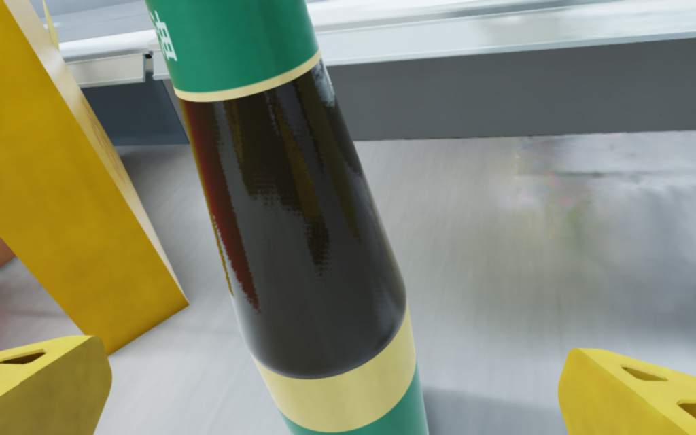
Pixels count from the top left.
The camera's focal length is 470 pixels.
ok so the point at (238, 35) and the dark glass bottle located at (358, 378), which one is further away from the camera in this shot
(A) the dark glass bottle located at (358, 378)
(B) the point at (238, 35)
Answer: (A) the dark glass bottle located at (358, 378)
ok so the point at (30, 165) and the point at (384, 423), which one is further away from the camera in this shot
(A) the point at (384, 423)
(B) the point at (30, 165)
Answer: (B) the point at (30, 165)
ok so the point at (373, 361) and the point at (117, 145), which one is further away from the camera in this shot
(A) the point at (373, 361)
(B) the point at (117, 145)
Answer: (B) the point at (117, 145)
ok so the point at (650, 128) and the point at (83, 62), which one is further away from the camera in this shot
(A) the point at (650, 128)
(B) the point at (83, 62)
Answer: (B) the point at (83, 62)
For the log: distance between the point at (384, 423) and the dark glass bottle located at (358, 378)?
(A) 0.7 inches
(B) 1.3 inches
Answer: (B) 1.3 inches
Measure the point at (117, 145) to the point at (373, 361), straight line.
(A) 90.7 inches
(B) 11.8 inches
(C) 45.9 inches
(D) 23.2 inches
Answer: (D) 23.2 inches
